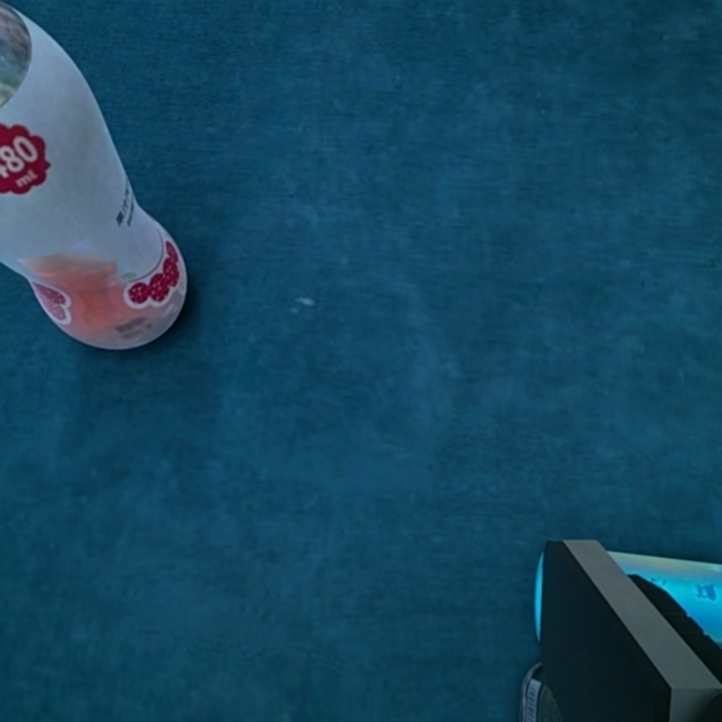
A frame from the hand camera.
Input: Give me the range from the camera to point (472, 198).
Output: 368 millimetres.
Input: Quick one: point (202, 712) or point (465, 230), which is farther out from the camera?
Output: Point (465, 230).
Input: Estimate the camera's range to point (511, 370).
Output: 334 millimetres.
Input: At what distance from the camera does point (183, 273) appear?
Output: 319 millimetres.
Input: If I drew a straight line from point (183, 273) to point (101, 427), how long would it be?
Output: 88 millimetres.
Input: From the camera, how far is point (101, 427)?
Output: 324 millimetres.
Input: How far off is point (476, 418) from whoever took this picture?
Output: 326 millimetres.
